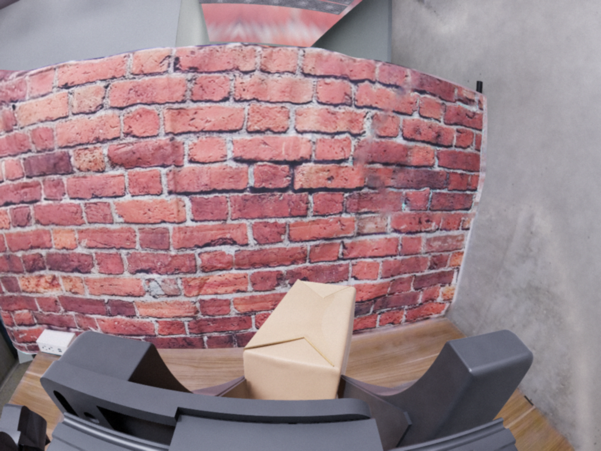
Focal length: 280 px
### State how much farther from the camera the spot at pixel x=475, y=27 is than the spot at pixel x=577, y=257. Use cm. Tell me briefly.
Around 23.6 cm, I think.

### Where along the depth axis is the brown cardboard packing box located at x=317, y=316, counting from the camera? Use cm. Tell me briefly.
Looks like 16.2 cm.

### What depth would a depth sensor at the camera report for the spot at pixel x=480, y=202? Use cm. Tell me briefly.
Depth: 80.5 cm.

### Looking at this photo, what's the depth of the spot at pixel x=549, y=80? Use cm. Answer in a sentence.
The camera is 47.5 cm from the spot at pixel x=549, y=80.

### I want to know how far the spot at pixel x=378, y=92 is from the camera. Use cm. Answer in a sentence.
I'd estimate 62.8 cm.

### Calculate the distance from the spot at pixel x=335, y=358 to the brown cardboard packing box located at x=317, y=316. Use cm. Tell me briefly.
Looks like 4.1 cm.

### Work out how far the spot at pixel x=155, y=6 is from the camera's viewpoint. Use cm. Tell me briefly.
Maybe 90.7 cm.

